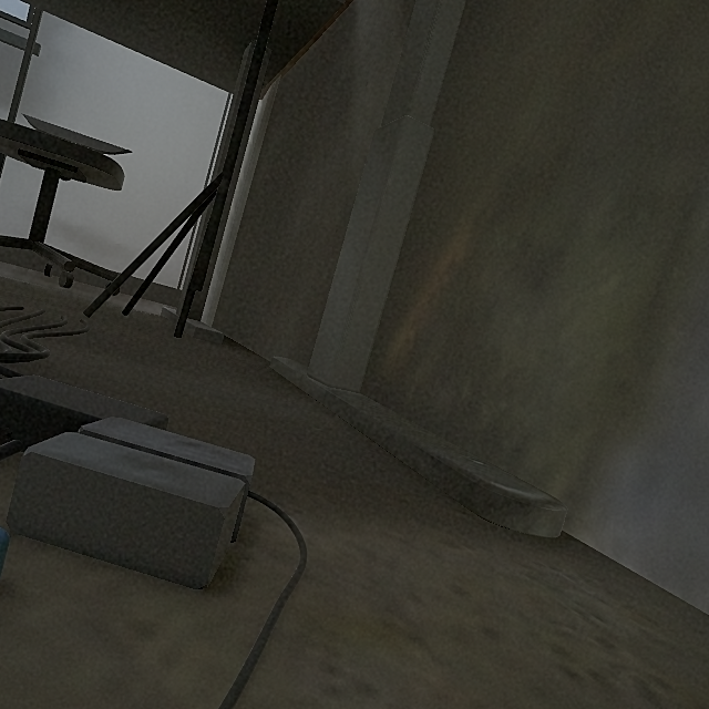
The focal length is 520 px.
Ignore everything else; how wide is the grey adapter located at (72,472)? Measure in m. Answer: 0.044
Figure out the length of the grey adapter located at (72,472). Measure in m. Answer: 0.079
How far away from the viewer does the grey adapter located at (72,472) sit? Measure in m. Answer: 0.182
